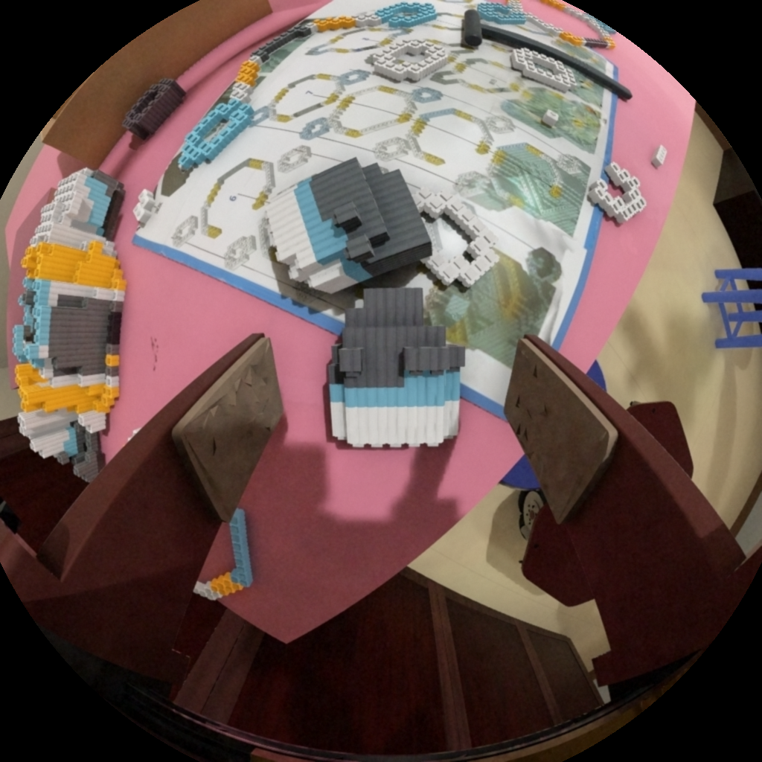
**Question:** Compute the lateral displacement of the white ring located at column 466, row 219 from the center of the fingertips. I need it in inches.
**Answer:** right by 1.1

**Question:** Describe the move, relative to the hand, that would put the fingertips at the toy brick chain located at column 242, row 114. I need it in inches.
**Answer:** left by 2.9 / up by 4.1 / forward by 2.8

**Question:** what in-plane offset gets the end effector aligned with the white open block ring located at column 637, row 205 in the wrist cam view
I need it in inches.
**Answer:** right by 5.0 / up by 2.8

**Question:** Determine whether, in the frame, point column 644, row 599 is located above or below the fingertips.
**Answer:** below

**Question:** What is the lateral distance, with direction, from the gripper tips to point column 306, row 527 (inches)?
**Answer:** left by 1.5

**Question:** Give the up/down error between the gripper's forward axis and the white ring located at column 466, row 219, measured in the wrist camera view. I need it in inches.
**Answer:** up by 1.6

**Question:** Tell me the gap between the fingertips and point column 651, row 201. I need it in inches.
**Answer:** 7.3

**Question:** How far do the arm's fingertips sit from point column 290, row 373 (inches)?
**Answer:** 2.2

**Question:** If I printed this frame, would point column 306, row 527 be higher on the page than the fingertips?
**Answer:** no

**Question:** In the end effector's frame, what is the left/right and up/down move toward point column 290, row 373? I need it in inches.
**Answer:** left by 1.6 / down by 0.7

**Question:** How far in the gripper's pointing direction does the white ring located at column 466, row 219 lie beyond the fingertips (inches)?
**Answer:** 1.9

